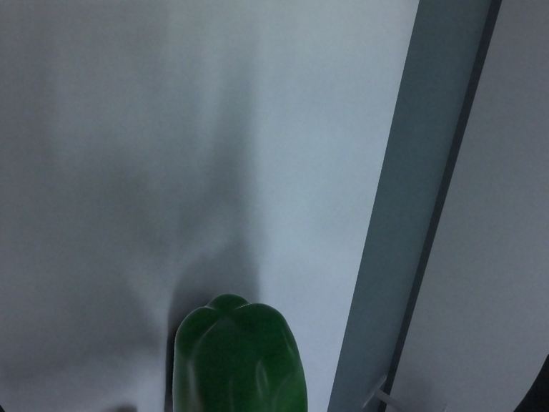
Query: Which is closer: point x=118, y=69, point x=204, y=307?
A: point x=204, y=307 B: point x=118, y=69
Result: B: point x=118, y=69
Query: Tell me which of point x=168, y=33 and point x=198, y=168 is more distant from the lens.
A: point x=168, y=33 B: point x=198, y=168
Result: B: point x=198, y=168
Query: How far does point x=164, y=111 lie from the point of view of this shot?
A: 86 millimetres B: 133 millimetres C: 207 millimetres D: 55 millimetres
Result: B: 133 millimetres
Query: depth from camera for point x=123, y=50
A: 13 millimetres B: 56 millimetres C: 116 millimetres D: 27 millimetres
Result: C: 116 millimetres
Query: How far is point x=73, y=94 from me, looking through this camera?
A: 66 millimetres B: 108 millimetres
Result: B: 108 millimetres
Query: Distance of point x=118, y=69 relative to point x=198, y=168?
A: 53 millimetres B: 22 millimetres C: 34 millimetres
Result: A: 53 millimetres
